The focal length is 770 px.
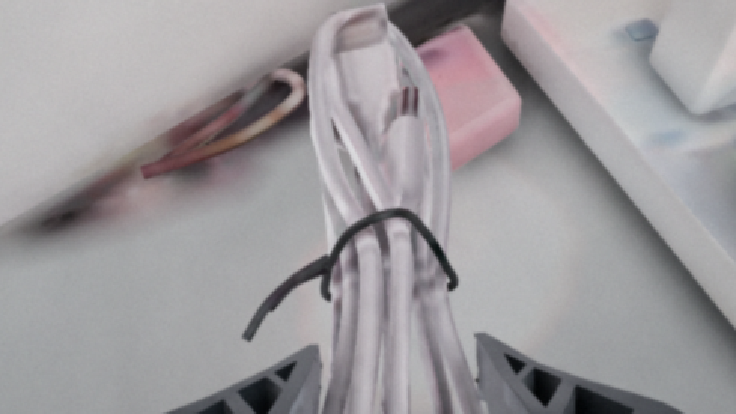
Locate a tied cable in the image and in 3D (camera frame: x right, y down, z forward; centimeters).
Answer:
[384,250], at (0.3, 0.7, 12.6)

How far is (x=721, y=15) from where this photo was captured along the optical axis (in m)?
0.211

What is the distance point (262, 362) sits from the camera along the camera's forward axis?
24.2cm

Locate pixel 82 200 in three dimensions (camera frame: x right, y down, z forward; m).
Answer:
(-0.101, -0.002, 0.279)

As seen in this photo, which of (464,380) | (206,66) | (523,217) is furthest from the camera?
(206,66)

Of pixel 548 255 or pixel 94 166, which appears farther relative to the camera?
pixel 94 166

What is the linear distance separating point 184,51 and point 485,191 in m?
0.121

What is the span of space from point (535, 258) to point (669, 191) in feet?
0.156

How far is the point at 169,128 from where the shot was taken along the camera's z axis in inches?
12.09

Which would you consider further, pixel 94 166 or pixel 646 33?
pixel 94 166

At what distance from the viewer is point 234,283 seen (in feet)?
0.842

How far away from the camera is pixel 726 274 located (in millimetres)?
220

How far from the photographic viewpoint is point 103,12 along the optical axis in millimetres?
251

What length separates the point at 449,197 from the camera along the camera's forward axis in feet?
0.461

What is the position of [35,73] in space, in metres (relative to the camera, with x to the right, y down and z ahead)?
(-0.107, -0.044, 0.253)

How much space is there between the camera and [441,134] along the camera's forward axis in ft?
0.479

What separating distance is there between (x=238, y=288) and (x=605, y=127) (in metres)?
0.132

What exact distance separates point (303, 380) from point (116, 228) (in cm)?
19.0
